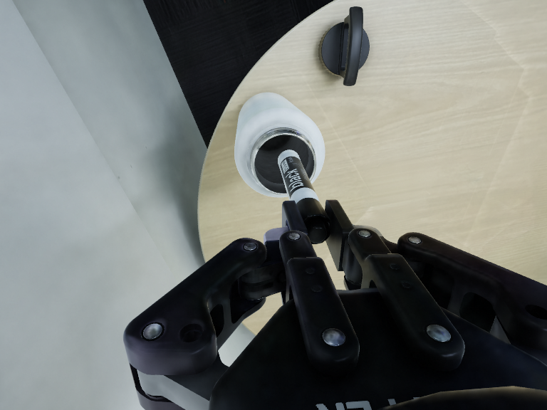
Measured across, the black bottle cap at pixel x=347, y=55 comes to 69 mm.
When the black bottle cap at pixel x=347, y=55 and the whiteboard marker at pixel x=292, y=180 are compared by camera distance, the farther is the black bottle cap.
